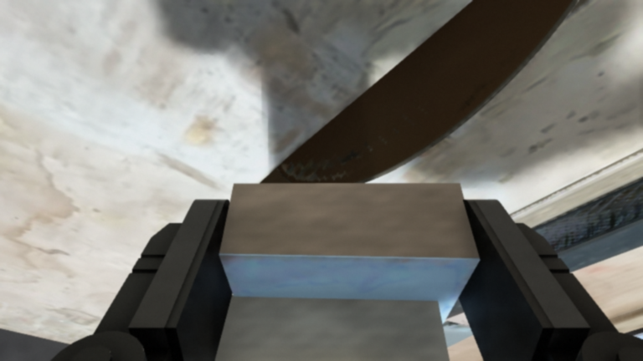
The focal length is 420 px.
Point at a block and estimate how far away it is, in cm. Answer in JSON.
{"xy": [410, 250], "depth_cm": 8.1}
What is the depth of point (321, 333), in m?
0.089
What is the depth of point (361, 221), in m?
0.085
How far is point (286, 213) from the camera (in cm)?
8.7
